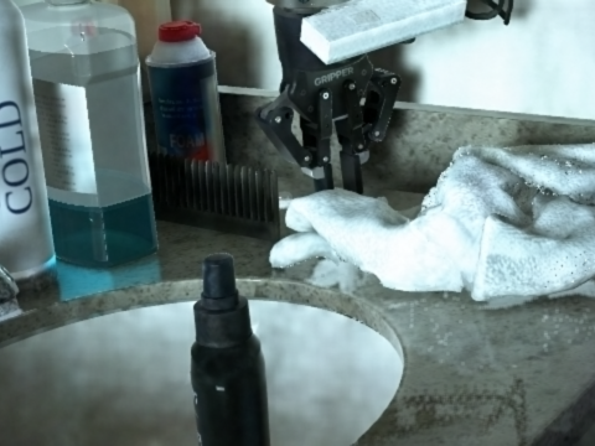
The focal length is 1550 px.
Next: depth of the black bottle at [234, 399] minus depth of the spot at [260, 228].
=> around -0.55 m
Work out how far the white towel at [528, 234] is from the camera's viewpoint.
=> around 1.12 m
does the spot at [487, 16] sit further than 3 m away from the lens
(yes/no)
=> no
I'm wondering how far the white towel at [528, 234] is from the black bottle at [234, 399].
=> around 0.43 m
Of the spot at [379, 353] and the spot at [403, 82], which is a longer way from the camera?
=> the spot at [403, 82]
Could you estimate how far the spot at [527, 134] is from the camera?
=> around 1.31 m
